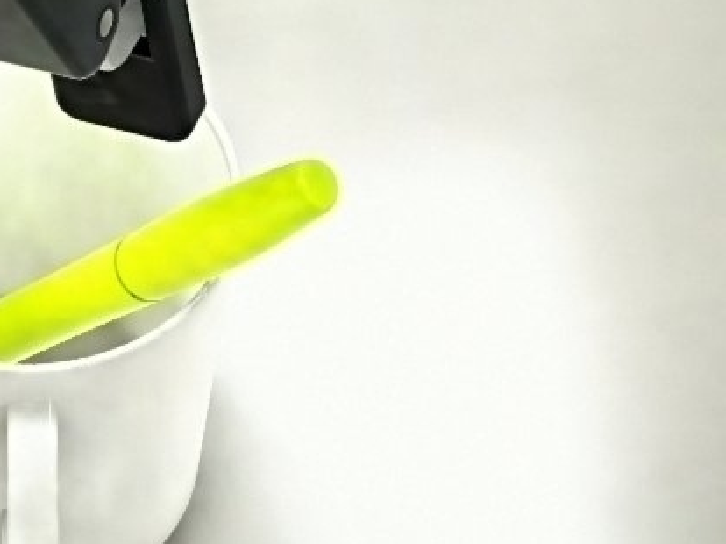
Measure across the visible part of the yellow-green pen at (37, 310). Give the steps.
Physical size ≈ 1.1 cm
Edges: (25, 286), (54, 345)
Apparent size = √((54 − 25)² + (345 − 286)²) = 66 px
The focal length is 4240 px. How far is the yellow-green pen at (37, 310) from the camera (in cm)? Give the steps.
Distance from the camera = focal length × physical size ÷ apparent size = 4240 × 1.1 ÷ 66 = 70.7 cm
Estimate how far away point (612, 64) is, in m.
0.827
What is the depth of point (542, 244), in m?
0.799
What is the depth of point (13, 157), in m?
0.751
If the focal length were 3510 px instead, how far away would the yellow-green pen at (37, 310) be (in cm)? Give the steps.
Distance from the camera = focal length × physical size ÷ apparent size = 3510 × 1.1 ÷ 66 = 58.5 cm
